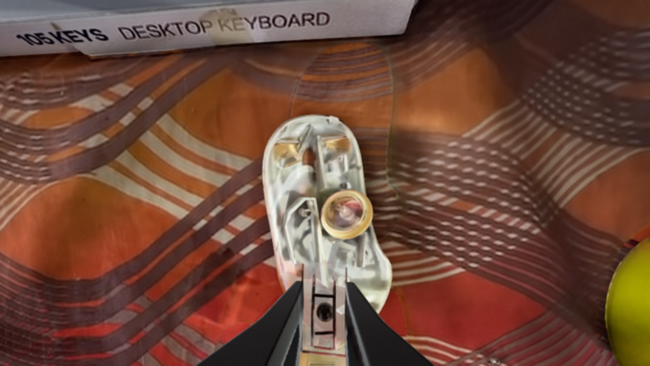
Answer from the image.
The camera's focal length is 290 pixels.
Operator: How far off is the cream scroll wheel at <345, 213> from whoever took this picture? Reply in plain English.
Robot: It's 13.6 centimeters away.
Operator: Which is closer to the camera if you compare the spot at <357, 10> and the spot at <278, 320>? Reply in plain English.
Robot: The spot at <278, 320> sits closer.
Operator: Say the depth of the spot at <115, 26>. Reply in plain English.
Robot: Approximately 14.1 centimeters.
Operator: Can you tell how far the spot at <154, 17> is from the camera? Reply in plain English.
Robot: Close to 13.7 centimeters.
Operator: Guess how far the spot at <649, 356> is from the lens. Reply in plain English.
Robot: Maybe 13.4 centimeters.
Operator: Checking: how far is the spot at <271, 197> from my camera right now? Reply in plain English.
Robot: Around 13.5 centimeters.
